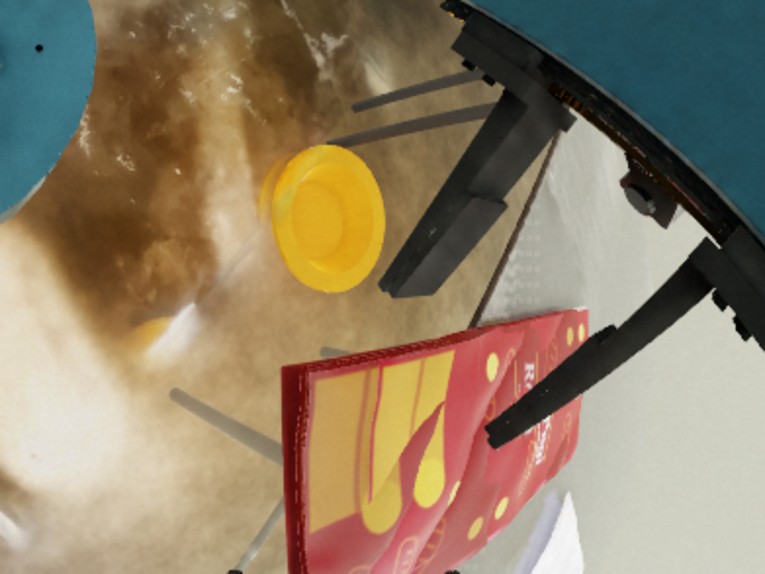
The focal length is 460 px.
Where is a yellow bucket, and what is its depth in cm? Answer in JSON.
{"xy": [319, 220], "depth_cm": 130.0}
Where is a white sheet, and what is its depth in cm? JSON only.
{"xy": [564, 571], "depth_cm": 37.2}
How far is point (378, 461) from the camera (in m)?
0.134
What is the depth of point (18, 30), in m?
0.494
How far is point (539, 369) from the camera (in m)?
0.230
